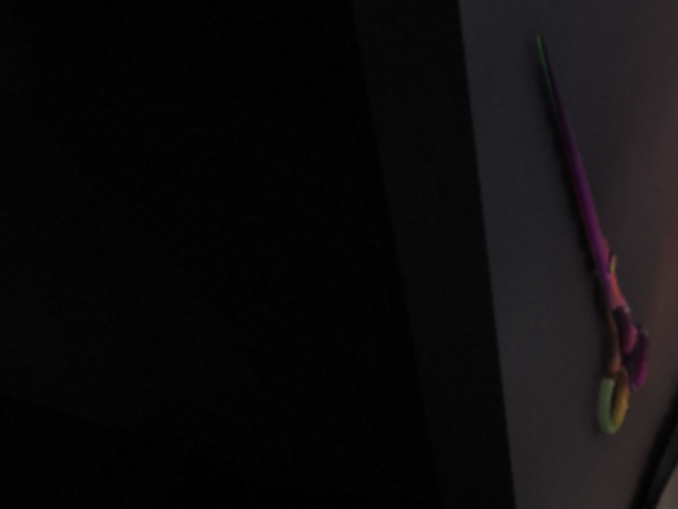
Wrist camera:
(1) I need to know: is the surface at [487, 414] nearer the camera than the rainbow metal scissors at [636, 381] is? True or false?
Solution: True
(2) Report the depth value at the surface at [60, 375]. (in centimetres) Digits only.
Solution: 110.7
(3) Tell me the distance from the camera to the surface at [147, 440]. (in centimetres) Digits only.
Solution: 106.5
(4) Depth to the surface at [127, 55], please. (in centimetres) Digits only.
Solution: 74.3
